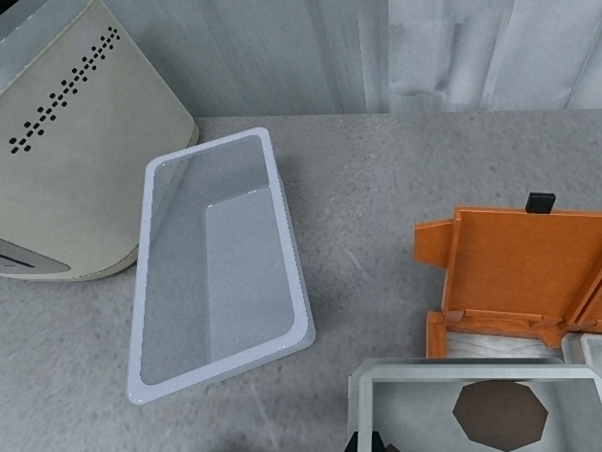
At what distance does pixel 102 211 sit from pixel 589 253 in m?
0.331

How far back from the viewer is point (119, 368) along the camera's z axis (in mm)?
305

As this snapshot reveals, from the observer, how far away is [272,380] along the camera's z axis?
0.262 meters

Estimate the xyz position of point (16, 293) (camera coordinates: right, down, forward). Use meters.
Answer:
(-0.240, 0.052, 0.372)

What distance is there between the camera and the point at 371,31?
28.1 centimetres

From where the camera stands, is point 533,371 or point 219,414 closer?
point 533,371

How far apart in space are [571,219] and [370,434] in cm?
11.8

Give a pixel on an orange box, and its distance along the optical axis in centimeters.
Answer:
(516, 300), 16.3 centimeters

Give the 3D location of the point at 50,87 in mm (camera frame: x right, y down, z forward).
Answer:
(-158, -97, 252)

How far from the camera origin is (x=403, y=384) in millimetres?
99

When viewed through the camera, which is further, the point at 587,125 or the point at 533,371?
the point at 587,125

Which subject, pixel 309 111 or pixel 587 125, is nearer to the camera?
pixel 587 125

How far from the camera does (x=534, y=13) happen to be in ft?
0.713

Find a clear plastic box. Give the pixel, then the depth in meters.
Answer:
[197,316], 0.287 meters

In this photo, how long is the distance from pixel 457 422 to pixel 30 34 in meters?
0.315

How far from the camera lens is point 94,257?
1.031 ft

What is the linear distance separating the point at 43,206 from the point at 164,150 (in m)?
0.113

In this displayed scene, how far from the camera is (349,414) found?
0.313 feet

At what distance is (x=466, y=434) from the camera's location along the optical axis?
3.52 inches
